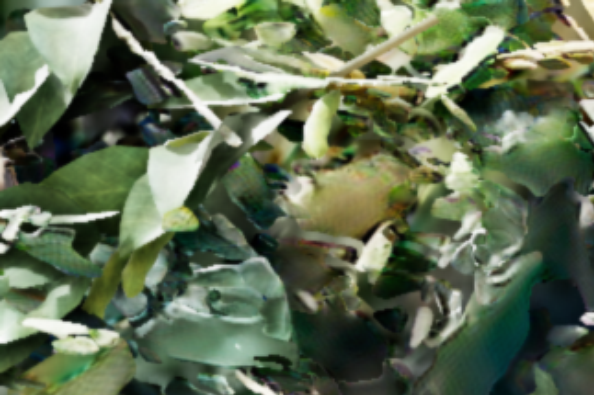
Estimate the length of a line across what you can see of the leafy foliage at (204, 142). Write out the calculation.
Physical span ≈ 7.2 cm
Edges: (143, 52), (254, 214)
Apparent span = √((254 − 143)² + (214 − 52)²) = 196 px
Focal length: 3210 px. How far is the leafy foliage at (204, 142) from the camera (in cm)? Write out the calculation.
Distance = focal length × physical span / apparent span = 3210 × 7.2 / 196 = 117.9 cm
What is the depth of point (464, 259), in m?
1.154
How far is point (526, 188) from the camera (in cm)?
119.5
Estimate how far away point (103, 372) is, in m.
1.118
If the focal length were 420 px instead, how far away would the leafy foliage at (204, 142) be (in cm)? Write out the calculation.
Distance = focal length × physical span / apparent span = 420 × 7.2 / 196 = 15.4 cm
